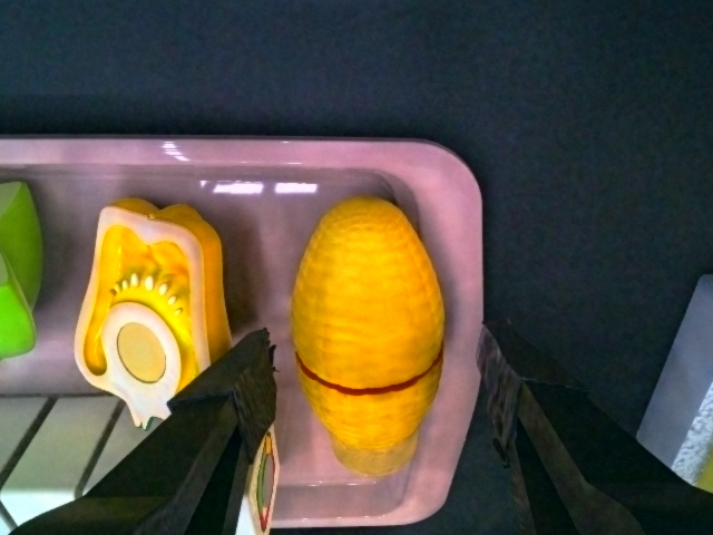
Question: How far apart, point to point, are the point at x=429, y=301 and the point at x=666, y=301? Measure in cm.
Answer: 8.2 cm

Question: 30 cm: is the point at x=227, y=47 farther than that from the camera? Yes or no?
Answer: no

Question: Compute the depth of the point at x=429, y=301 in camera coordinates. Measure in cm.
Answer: 12.2 cm

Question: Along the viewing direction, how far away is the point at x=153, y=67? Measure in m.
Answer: 0.124 m

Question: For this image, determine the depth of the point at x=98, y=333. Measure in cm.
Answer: 14.8 cm

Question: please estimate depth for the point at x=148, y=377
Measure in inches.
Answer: 5.5 in

